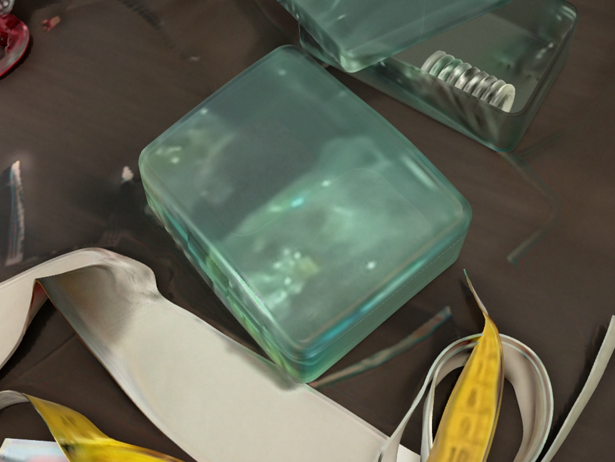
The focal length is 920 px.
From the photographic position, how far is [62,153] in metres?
0.42

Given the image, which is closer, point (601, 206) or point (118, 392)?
point (118, 392)

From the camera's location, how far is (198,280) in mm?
384

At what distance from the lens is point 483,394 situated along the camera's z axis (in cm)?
32.6

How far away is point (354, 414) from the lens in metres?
0.35

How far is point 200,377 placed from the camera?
359mm

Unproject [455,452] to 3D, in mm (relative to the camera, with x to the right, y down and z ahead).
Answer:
(51, 76, 320)

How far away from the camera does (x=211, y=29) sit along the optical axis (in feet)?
1.48

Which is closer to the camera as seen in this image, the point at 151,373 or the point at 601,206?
the point at 151,373

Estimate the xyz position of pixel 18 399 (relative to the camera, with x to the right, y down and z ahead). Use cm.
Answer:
(-11.1, 6.4, 35.3)

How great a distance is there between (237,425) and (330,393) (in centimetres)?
3.7

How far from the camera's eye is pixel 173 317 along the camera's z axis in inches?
14.61

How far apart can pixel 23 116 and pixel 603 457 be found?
29.2 centimetres

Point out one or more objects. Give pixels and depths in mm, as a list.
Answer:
- translucent green box (343,238): 349 mm
- yellow tape measure (469,411): 325 mm
- beige strip (257,406): 353 mm
- curled cream elastic (519,374): 347 mm

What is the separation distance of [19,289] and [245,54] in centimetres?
15.4

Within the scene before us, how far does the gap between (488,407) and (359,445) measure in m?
0.05

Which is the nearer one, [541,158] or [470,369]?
[470,369]

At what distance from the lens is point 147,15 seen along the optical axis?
0.46m
